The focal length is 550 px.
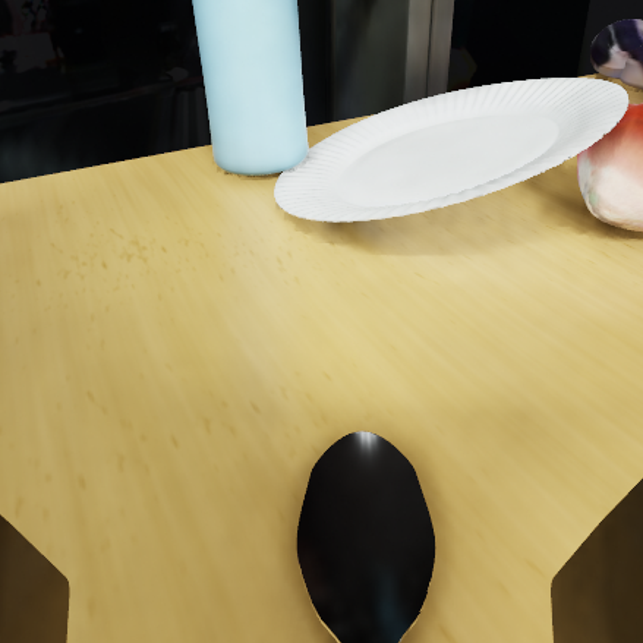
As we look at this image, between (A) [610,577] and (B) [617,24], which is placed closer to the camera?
(A) [610,577]

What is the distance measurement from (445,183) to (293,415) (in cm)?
16.5

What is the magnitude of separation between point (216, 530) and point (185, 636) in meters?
0.026

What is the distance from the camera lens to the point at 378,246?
30.6cm

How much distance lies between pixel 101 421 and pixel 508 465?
5.60 inches

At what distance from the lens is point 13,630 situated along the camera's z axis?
0.203 ft

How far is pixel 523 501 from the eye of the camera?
0.191m

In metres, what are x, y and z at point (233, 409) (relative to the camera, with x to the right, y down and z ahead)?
(-0.032, 0.026, 0.220)

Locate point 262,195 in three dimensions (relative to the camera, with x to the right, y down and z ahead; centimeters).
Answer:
(-3.9, -9.0, 35.8)

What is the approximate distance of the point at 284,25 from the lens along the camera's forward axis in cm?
31.7

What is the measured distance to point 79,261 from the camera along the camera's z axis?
0.299m

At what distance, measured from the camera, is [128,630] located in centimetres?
16.7

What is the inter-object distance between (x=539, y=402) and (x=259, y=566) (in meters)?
0.114

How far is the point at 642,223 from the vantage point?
0.960 ft

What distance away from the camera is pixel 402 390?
22.6 cm
